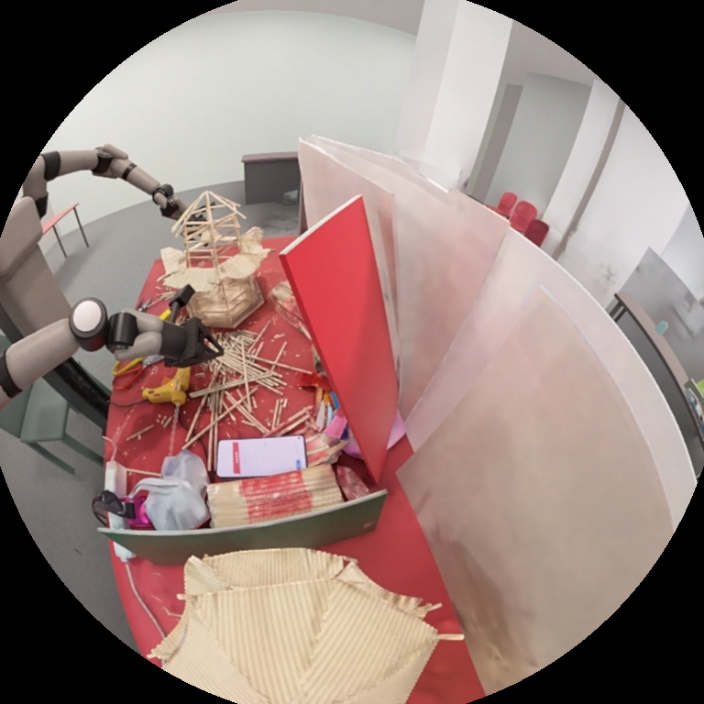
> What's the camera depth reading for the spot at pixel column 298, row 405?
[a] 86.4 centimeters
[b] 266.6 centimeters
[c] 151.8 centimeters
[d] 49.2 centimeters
[d] 49.2 centimeters
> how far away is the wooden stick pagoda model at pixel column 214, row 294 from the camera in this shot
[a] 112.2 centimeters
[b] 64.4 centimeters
[b] 64.4 centimeters
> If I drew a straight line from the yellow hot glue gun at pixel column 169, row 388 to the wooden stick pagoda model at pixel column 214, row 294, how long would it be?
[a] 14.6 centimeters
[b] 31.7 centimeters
[b] 31.7 centimeters
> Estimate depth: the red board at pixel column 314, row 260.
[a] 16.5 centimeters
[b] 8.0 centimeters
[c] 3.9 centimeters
[a] 16.5 centimeters
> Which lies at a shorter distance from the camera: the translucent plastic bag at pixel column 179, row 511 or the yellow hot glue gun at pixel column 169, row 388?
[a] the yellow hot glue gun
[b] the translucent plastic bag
[b] the translucent plastic bag
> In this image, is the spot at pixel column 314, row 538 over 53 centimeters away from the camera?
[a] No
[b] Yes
[a] No
